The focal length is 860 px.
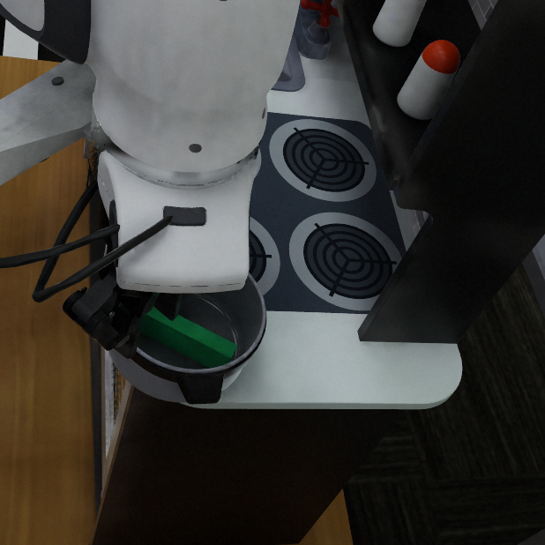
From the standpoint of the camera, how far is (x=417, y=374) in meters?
0.772

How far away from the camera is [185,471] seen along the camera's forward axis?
0.950 metres

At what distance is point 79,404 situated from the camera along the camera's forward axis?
1.247 metres

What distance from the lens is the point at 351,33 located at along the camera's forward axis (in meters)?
0.713

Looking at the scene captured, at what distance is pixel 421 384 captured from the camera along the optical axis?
76.7 cm

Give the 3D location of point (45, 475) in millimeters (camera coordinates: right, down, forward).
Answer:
(-309, 277, 1171)

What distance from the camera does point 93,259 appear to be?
1311mm

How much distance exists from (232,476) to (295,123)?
0.403 meters

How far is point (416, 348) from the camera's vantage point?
79.0 centimetres

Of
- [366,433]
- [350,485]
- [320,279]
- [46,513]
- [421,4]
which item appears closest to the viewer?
[421,4]

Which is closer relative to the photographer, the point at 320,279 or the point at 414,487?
the point at 320,279

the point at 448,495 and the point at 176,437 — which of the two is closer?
the point at 176,437

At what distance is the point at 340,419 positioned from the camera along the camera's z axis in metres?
0.898

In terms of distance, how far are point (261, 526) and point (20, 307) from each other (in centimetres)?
50.2

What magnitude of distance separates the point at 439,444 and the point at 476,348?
280mm

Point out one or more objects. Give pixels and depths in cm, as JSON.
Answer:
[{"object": "red tap handle", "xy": [326, 11], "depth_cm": 97.2}]

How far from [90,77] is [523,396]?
158.8 cm

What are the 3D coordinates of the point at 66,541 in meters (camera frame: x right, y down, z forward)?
(-0.270, 0.353, 1.126)
